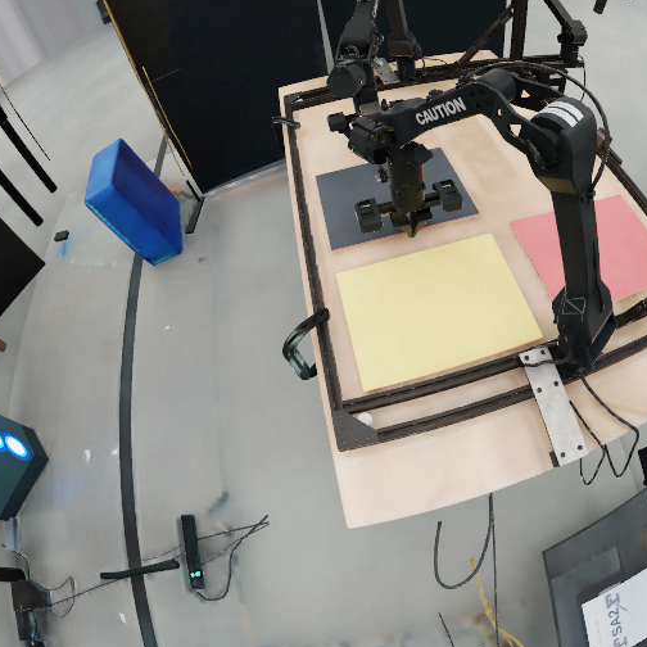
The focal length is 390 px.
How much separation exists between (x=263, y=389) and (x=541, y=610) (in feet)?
4.348

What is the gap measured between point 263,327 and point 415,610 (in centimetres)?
124.3

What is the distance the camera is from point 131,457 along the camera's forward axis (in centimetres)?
146.9

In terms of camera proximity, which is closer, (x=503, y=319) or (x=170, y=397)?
(x=503, y=319)

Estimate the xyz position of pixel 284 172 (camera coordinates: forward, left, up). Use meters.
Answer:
(2.045, 0.230, 0.842)

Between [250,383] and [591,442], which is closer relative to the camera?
[591,442]

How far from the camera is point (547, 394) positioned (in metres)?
0.500

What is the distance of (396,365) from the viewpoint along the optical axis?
59.8 centimetres

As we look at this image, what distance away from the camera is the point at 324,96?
0.980 meters

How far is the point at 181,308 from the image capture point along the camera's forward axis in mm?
1760

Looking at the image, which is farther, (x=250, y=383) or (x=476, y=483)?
(x=250, y=383)

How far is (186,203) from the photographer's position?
210.5 centimetres

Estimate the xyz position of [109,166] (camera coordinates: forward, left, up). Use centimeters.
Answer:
(154.4, 104.4, 70.6)

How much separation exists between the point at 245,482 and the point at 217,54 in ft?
5.843

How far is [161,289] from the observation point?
1843mm

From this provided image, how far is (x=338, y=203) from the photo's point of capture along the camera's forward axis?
77.9cm

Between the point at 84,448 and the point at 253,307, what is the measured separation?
107.9 cm
